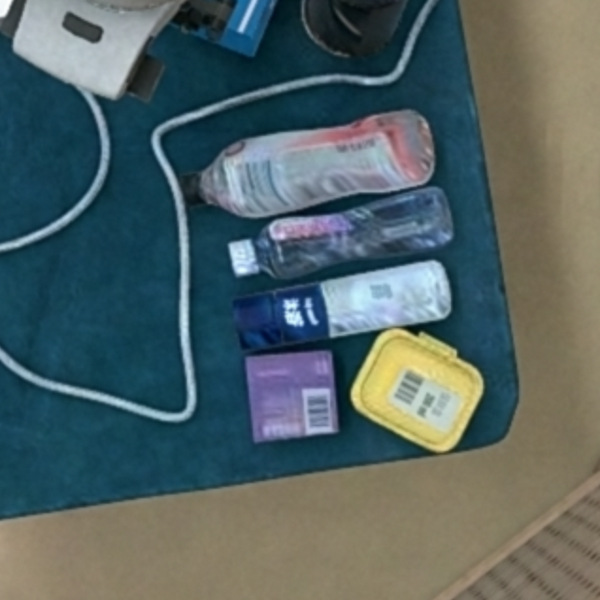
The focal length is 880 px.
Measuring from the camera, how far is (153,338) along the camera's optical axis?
0.757 m

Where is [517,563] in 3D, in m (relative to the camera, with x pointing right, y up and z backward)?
(0.335, -0.403, -1.355)

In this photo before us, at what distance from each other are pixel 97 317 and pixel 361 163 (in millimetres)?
260

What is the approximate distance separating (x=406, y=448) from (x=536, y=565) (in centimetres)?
65.6

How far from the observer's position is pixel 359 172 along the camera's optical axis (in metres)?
0.715

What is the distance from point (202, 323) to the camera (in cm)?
75.9

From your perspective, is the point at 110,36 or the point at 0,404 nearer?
the point at 110,36

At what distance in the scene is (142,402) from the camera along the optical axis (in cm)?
75.3

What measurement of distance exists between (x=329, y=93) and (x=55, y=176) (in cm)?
25.0

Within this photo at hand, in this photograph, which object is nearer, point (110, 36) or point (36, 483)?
point (110, 36)

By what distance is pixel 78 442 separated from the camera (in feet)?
2.460

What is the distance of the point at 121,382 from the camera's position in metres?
0.754

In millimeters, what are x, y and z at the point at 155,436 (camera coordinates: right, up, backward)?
(-121, -114, -751)

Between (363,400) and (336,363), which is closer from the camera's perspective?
(363,400)

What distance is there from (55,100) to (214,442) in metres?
0.327

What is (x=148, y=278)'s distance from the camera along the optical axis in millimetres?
761

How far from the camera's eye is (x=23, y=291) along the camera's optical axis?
2.490 feet
